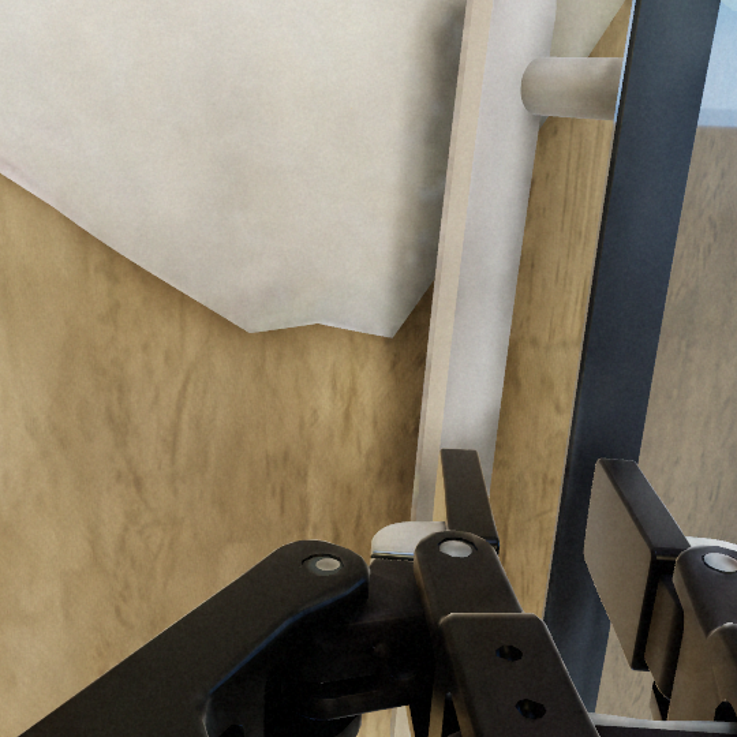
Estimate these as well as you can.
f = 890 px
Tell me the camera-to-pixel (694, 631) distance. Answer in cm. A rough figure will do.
11 centimetres

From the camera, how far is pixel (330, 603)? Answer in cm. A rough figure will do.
11 centimetres

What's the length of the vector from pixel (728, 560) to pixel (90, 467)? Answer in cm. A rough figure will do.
15 centimetres

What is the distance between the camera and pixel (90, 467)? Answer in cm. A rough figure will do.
21 centimetres

